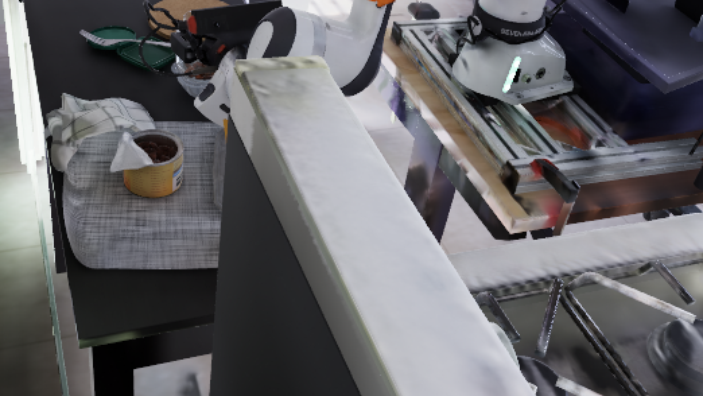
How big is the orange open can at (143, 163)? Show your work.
True span ≈ 9.8 cm
Endpoints: (112, 163), (182, 163)
Span in pixels = 182 - 112 = 70 px
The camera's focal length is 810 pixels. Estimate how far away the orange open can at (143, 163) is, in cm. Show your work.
Depth = focal length · true span / span in pixels = 810 · 9.8 / 70 = 113.4 cm
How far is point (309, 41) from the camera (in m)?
1.053
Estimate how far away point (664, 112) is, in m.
1.459
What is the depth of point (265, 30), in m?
1.064
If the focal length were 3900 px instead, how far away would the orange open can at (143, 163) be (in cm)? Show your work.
Depth = focal length · true span / span in pixels = 3900 · 9.8 / 70 = 546.0 cm
